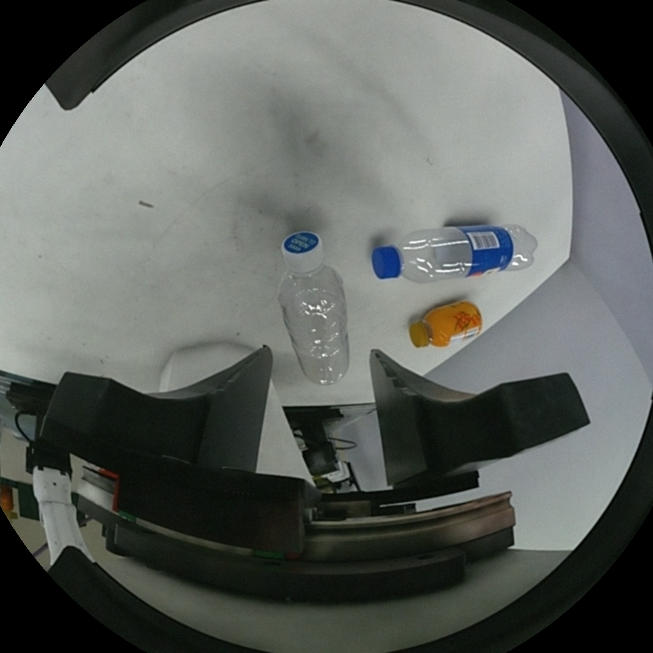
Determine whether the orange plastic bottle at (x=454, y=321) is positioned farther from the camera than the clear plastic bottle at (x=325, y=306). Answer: Yes.
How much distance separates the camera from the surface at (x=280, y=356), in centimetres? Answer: About 36.9 cm.
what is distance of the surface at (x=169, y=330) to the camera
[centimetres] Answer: About 25.2 cm.
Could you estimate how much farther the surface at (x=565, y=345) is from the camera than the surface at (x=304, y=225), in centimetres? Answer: About 24.5 cm.
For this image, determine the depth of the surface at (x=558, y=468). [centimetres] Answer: About 38.8 cm.
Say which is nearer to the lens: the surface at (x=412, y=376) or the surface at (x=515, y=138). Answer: The surface at (x=412, y=376).
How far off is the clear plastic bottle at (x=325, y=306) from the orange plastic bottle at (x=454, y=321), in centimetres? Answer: About 24.4 cm.
